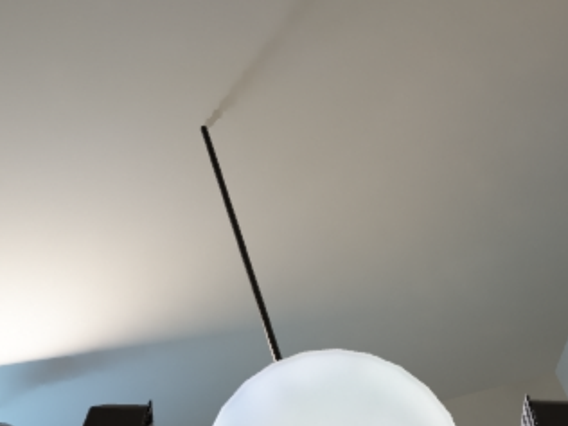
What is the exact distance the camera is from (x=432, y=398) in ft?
0.45

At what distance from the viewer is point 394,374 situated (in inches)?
5.47

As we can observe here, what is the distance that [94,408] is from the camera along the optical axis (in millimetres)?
139

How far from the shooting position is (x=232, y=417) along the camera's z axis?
136mm

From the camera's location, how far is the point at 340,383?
13.8 cm

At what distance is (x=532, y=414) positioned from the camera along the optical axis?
13.6 cm

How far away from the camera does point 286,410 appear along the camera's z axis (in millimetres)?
136

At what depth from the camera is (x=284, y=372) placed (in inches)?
5.49
